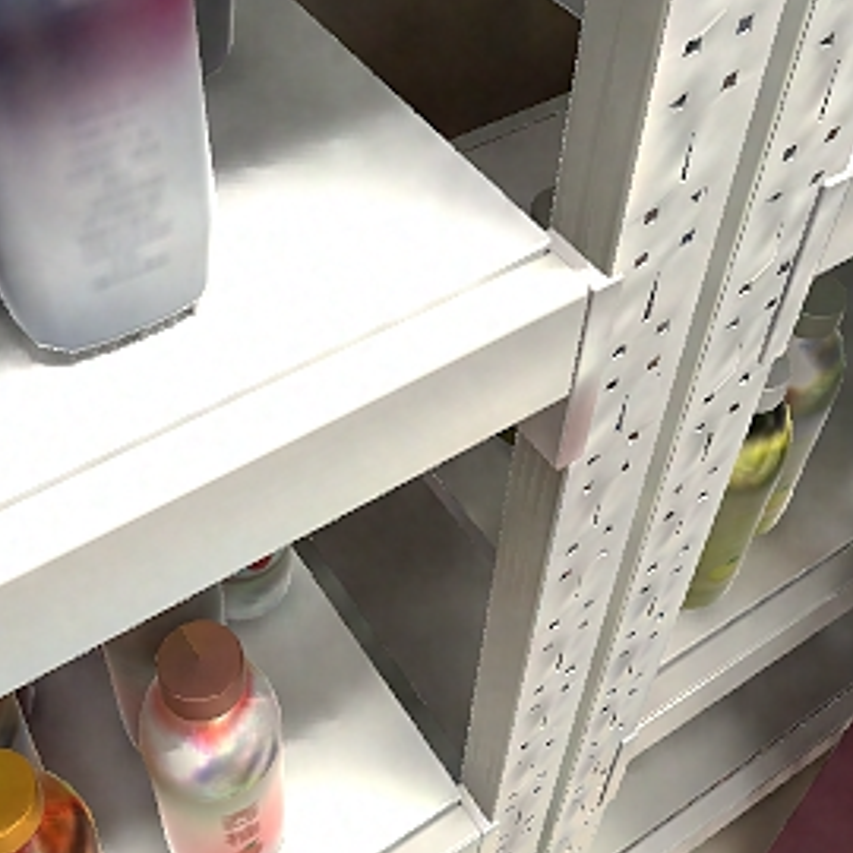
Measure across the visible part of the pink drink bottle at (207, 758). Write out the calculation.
True size ≈ 6.2 cm
Endpoints: (145, 762), (284, 754)
Size in the image = √((284 - 145)² + (762 - 754)²) = 139 px
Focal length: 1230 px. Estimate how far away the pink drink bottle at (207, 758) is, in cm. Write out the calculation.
Depth = focal length · true size / size in the image = 1230 · 6.2 / 139 = 54.9 cm
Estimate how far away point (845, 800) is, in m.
0.901
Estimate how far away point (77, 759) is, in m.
0.691
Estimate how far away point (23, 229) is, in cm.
30.4
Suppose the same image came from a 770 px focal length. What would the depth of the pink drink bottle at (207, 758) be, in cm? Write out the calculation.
Depth = focal length · true size / size in the image = 770 · 6.2 / 139 = 34.3 cm
